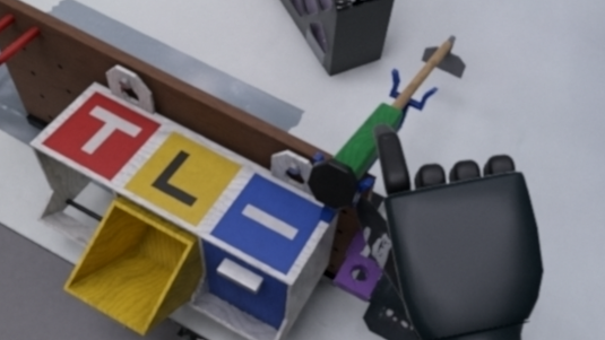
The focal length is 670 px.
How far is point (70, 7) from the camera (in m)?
0.797
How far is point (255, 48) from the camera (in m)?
0.799
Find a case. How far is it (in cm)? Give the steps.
Pixel: (106, 125)
Edge pixels: (52, 123), (321, 274)
Apparent span = sqrt((321 - 52)^2 + (274 - 123)^2) = 308 px
Actual span ≈ 24.6 cm
Depth = focal length * actual span / apparent span = 670 * 24.6 / 308 = 53.5 cm
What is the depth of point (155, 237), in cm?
57.8
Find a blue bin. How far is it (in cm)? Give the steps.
Pixel: (270, 303)
Edge pixels: (206, 264), (285, 308)
Apparent span = sqrt((285 - 206)^2 + (308 - 264)^2) = 90 px
Actual span ≈ 7.3 cm
Depth = focal length * actual span / apparent span = 670 * 7.3 / 90 = 54.3 cm
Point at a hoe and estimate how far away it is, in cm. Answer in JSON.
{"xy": [326, 183], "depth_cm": 42.9}
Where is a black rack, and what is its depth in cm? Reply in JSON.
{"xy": [363, 23], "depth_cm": 74.0}
